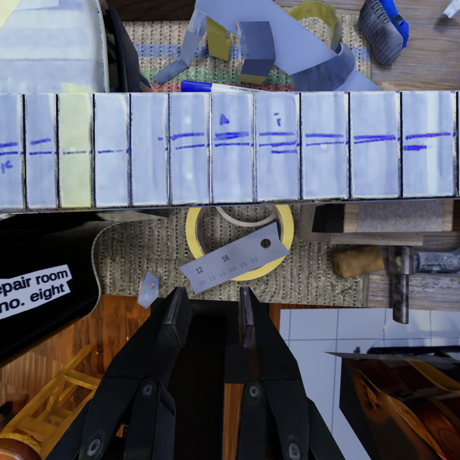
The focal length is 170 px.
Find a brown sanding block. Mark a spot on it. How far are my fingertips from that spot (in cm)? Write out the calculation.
Where the fingertips would meet: at (213, 301), depth ≈ 10.4 cm
Brown sanding block: at (343, 262), depth ≈ 16.6 cm
Ahead = object depth - fingertip depth = 16.6 - 10.4 = 6.2 cm
Right of the fingertips ≈ 12.1 cm
Down from the fingertips ≈ -1.1 cm
Straight-line distance = √(ahead² + right² + down²) = √(6.2² + 12.1² + (-1.1)²) = 13.6 cm
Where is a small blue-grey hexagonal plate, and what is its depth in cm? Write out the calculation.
Pixel: (147, 293)
Edges: (146, 309), (152, 268)
Span in the image = √((152 - 146)² + (309 - 268)²) = 41 px
Real span ≈ 4.3 cm
Depth = focal length × real span / span in the image = 170 × 4.3 / 41 = 17.8 cm
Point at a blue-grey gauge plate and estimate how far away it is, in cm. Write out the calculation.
Pixel: (204, 271)
Edges: (189, 280), (279, 239)
Span in the image = √((279 - 189)² + (280 - 239)²) = 99 px
Real span ≈ 9.3 cm
Depth = focal length × real span / span in the image = 170 × 9.3 / 99 = 16.0 cm
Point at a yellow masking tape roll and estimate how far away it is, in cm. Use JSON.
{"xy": [194, 241], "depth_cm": 15.6}
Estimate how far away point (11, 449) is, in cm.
59.9
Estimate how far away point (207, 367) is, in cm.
50.0
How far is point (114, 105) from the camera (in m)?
0.078
